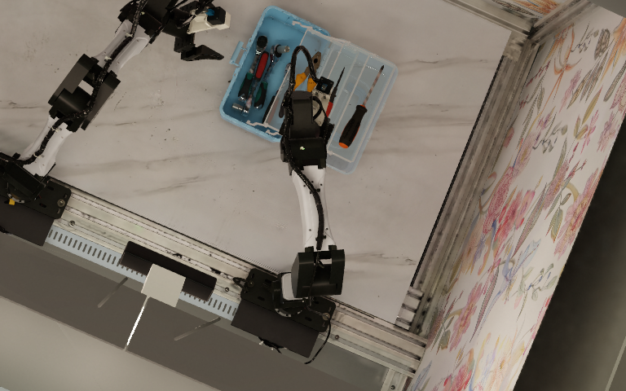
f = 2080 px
the socket wrench seen at (275, 47) depth from viewpoint	4.48 m
the surface at (326, 327) depth	4.43 m
range the socket wrench seen at (275, 47) to the surface at (597, 248)	0.89 m
